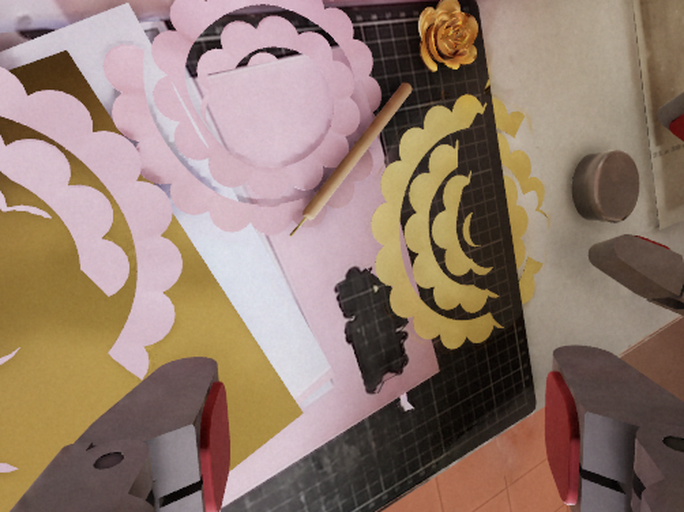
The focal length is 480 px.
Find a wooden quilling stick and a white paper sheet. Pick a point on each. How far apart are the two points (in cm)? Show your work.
Wooden quilling stick: at (327, 189), depth ≈ 26.6 cm
White paper sheet: at (299, 360), depth ≈ 27.3 cm
Offset in the image plane ≈ 9.7 cm
Depth offset = 27.3 - 26.6 = 0.7 cm
Distance = √(offset in the image plane² + depth offset²) = √(9.7² + 0.7²) = 9.7 cm
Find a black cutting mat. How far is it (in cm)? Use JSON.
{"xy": [446, 403], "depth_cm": 33.3}
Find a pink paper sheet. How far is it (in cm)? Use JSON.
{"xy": [308, 253], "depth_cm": 27.2}
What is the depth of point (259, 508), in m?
0.272
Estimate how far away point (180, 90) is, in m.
0.232
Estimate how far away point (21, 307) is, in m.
0.206
